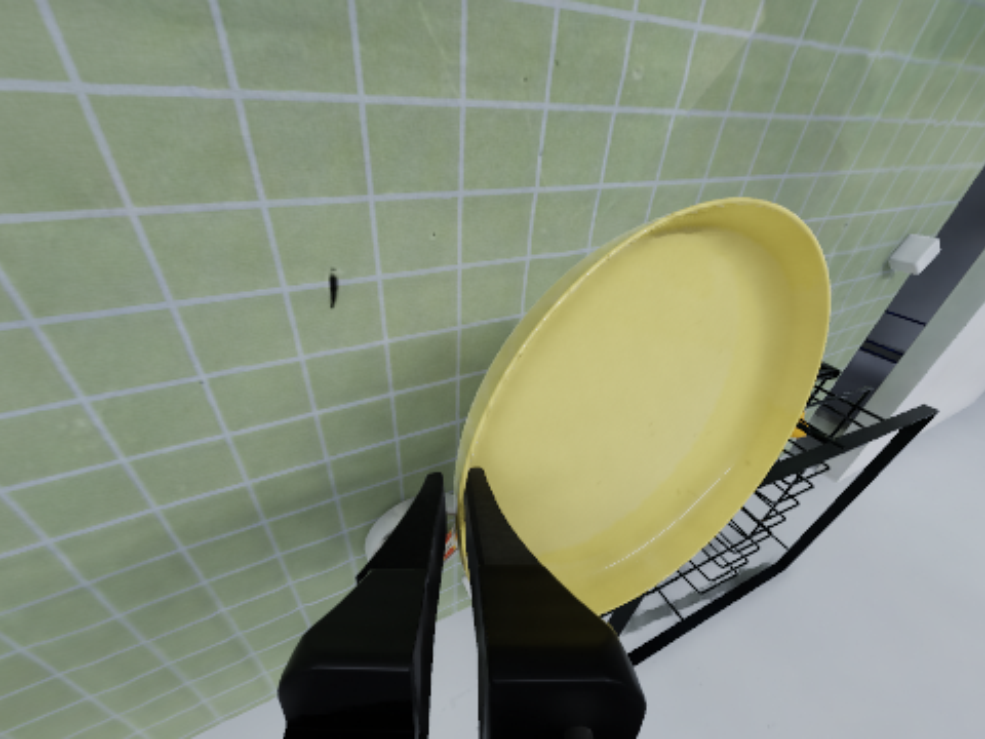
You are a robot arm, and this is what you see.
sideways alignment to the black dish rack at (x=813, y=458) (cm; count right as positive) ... +27.4
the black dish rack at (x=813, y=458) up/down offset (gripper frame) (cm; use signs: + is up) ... -9.5
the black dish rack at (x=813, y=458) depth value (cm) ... 29.7
